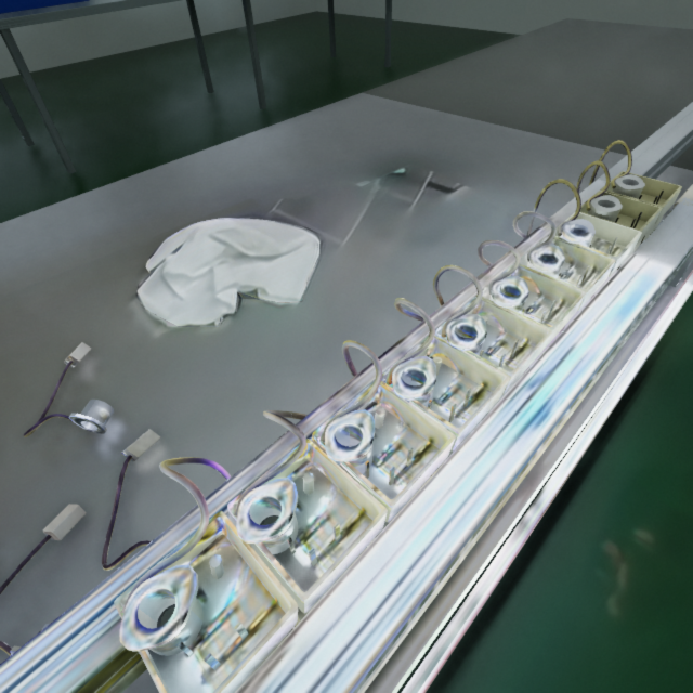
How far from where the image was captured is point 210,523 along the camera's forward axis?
0.621 ft

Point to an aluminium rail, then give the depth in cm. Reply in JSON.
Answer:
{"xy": [327, 650], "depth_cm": 16.9}

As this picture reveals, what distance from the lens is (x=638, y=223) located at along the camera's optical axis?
0.37 meters

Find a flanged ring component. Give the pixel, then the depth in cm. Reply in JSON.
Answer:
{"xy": [147, 605], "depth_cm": 16.7}

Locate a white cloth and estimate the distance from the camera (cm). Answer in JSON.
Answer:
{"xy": [217, 266], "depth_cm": 52.4}

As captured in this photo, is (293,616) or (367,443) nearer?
(293,616)

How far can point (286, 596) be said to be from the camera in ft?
0.55

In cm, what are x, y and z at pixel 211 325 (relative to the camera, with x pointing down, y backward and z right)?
(-2.3, -48.6, -14.7)

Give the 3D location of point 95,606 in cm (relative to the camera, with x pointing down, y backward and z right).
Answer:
(10.7, -18.3, -10.3)

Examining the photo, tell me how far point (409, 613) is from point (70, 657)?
0.13 meters

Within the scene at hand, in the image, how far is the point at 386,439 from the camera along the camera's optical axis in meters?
0.23

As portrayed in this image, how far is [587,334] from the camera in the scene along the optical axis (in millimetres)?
285

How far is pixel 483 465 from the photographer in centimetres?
22.2

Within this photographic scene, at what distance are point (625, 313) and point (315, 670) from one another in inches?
10.86

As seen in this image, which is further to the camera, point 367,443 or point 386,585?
point 367,443

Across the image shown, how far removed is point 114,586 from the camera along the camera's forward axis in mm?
188

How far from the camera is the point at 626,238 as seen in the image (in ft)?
1.14

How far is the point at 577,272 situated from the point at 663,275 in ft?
0.20

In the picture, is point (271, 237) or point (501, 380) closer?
point (501, 380)
